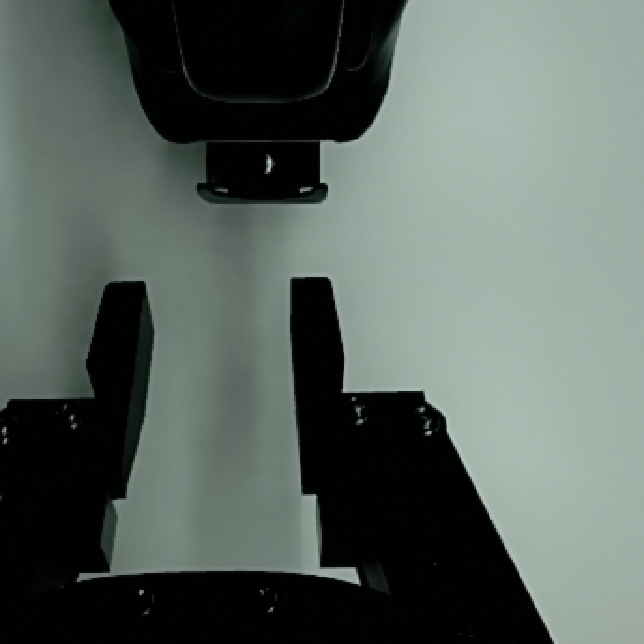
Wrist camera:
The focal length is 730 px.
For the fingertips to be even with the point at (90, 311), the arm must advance 1 in.
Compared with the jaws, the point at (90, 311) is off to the left.
